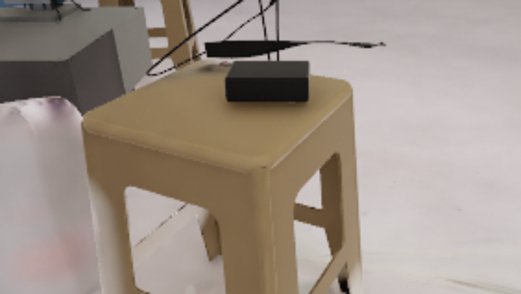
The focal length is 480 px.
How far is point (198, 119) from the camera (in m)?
0.61
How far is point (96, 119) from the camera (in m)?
0.61
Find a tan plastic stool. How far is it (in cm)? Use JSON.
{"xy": [230, 178], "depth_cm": 54.4}
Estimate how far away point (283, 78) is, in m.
0.62
